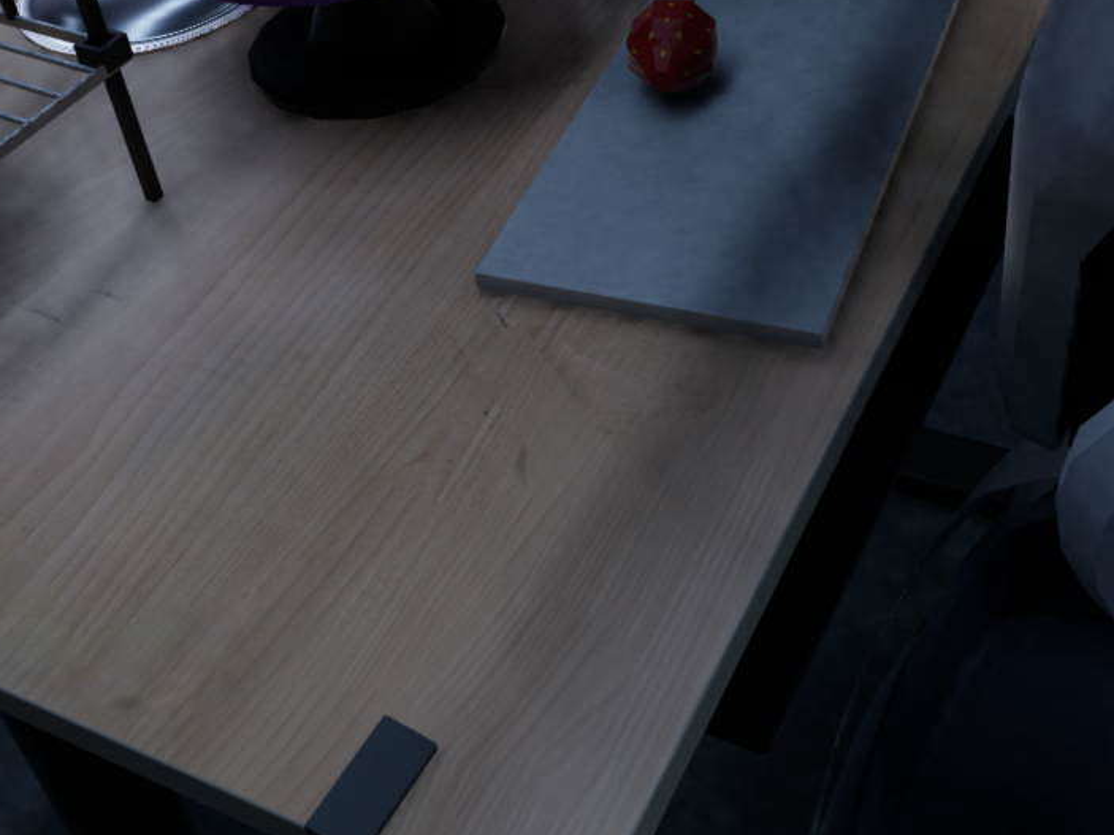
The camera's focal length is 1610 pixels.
width of the whole strawberry at pixel column 679, row 38 in scene: 3.9 cm
depth to the cake stand at pixel column 450, row 37: 75.3 cm
the whole strawberry at pixel column 679, row 38 camera range: 66.8 cm
